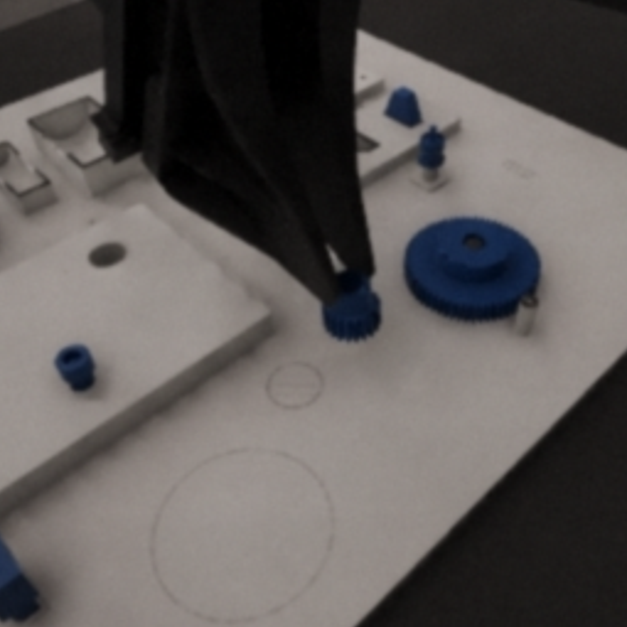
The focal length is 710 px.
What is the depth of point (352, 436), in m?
0.269
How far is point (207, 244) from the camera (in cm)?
35.0
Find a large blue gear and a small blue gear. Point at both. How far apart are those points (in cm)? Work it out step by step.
Large blue gear: at (463, 286), depth ~ 31.3 cm
Small blue gear: at (355, 315), depth ~ 25.9 cm
Gap across the image ~ 4.8 cm
Depth gap = 31.3 - 25.9 = 5.4 cm
Straight-line distance = sqrt(gap across the image**2 + depth gap**2) = sqrt(4.8**2 + 5.4**2) = 7.2 cm
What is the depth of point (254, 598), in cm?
22.5
